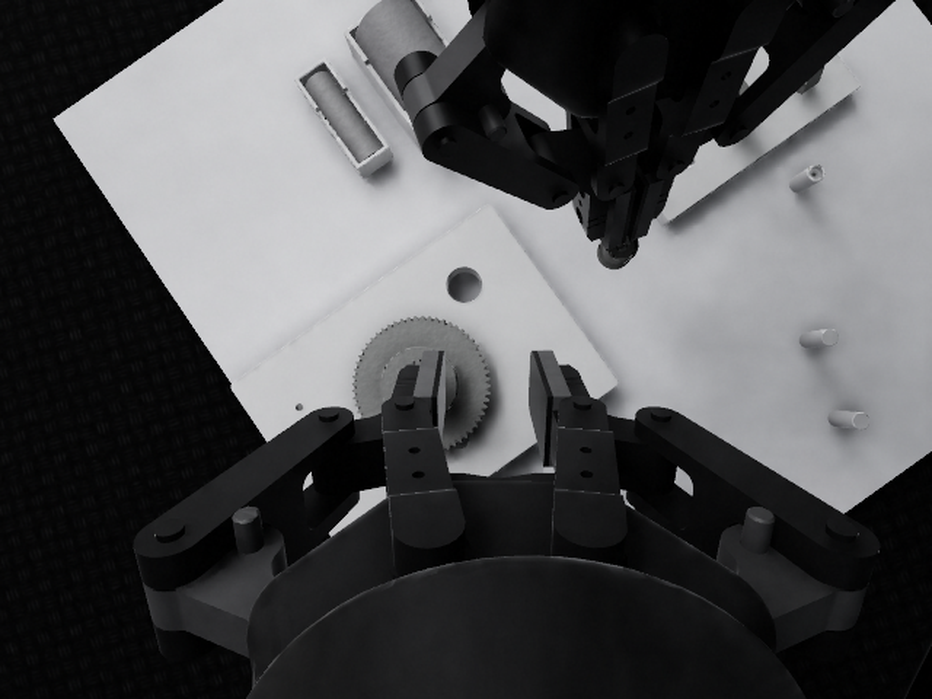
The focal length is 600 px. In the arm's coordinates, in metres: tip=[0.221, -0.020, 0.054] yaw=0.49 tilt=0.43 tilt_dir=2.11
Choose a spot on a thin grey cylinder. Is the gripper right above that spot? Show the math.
Thin grey cylinder: at (322, 93)
Spot straight below the gripper: (486, 384)
Gap right in the image ≈ -0.078 m
Gap up in the image ≈ 0.139 m
Image right, in the arm's axes = (cos(yaw), sin(yaw)) = (cos(0.49), sin(0.49)) = (0.882, 0.471)
Image up, in the arm's axes = (-sin(yaw), cos(yaw)) = (-0.471, 0.882)
Move = gap right · image right + gap up · image up = -0.078 · (0.882, 0.471) + 0.139 · (-0.471, 0.882) = (-0.134, 0.086) m
New position = tip + move = (0.221, -0.020) + (-0.134, 0.086) = (0.087, 0.066) m
Length of the move = √((-0.134)² + 0.086²) = 0.159 m
Lined up (within 0.02 m)? 0.159 ≥ 0.02, so no
